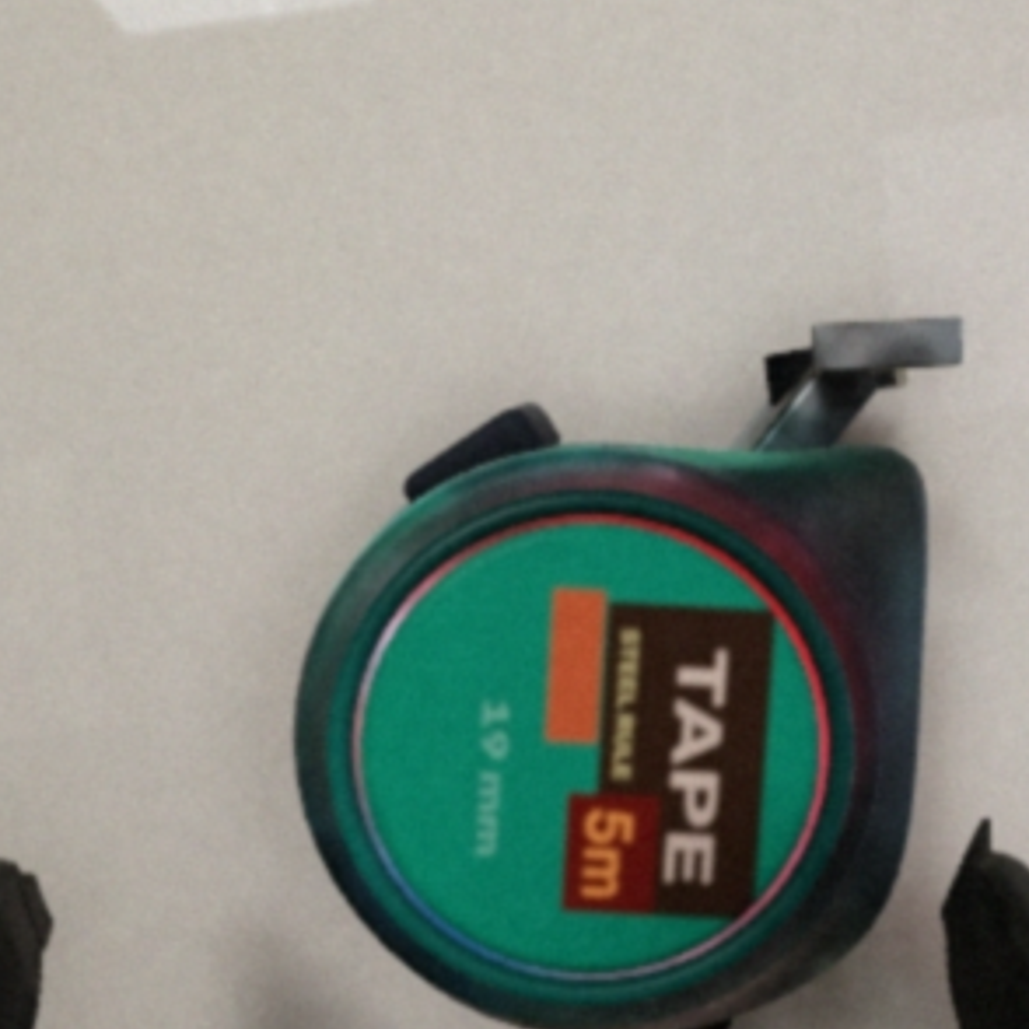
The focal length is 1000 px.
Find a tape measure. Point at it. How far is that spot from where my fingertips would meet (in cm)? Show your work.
Where the fingertips would meet: at (497, 896), depth ≈ 10.2 cm
Tape measure: at (547, 680), depth ≈ 9.7 cm
Ahead = object depth - fingertip depth = 9.7 - 10.2 = -0.5 cm
Right of the fingertips ≈ 0.5 cm
Down from the fingertips ≈ -2.3 cm
Straight-line distance = sqrt(ahead^2 + right^2 + down^2) = sqrt((-0.5)^2 + 0.5^2 + (-2.3)^2) = 2.4 cm
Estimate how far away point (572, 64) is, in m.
0.134
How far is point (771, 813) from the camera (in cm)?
9.8
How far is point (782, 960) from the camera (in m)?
0.104
